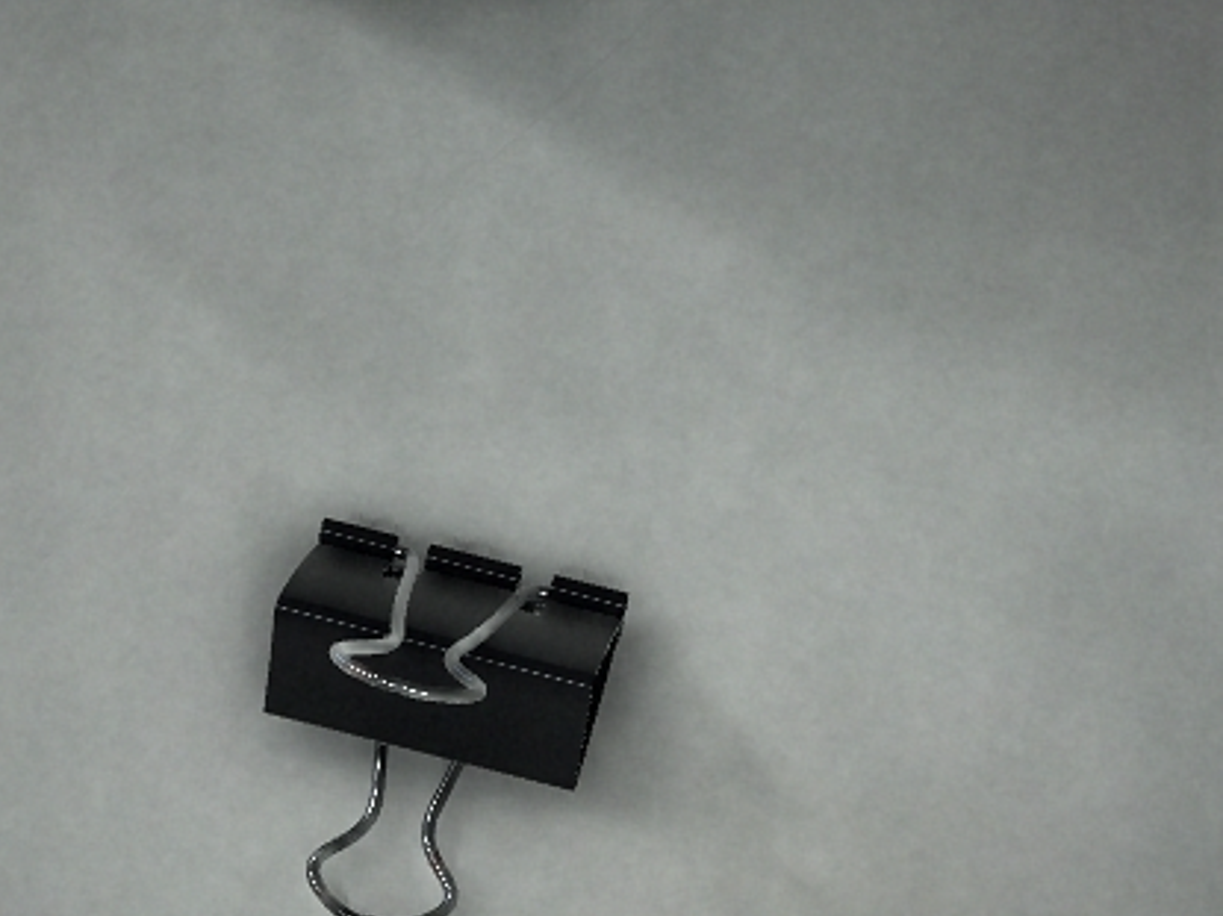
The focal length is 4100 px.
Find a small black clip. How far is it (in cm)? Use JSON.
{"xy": [481, 661], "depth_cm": 40.5}
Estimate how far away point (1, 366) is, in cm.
44.1
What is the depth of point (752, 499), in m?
0.433
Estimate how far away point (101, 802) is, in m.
0.416
